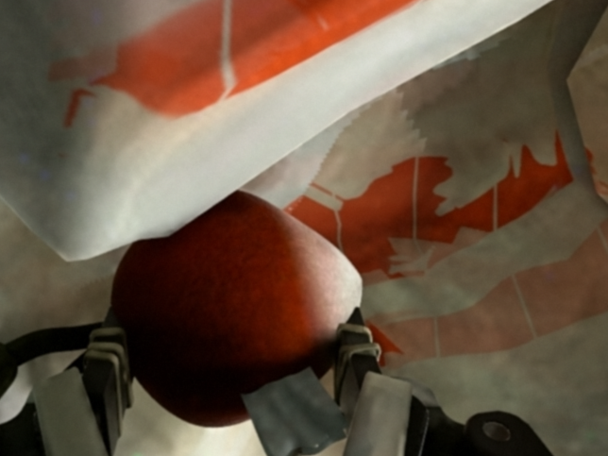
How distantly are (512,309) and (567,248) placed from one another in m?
0.04

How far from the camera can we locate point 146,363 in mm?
147

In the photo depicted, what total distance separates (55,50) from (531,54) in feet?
0.65

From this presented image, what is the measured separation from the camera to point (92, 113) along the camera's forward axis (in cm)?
9.4

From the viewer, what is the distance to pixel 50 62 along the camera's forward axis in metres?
0.09

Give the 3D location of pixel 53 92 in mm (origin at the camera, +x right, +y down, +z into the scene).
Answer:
(-45, -24, 95)

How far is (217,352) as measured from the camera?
14.0 cm

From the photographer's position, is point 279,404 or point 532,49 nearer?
point 279,404

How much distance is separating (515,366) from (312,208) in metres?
0.10

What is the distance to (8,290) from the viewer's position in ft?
0.58

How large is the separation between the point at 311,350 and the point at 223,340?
0.080ft

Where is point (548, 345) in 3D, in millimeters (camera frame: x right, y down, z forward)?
(91, 44, 227)

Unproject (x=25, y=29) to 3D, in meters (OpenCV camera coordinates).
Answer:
(-0.051, -0.036, 0.096)

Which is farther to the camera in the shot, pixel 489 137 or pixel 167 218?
pixel 489 137

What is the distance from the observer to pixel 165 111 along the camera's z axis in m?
0.09

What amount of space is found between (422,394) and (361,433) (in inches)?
1.32

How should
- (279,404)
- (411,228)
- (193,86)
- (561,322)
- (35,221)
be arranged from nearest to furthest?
(193,86) → (35,221) → (279,404) → (561,322) → (411,228)

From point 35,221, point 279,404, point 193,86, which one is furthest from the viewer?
point 279,404

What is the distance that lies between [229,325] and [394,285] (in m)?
0.13

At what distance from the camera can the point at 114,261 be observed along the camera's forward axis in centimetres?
21.6

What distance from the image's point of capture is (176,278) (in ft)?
0.46

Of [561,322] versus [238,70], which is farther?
[561,322]

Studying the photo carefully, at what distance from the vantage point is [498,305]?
0.24m
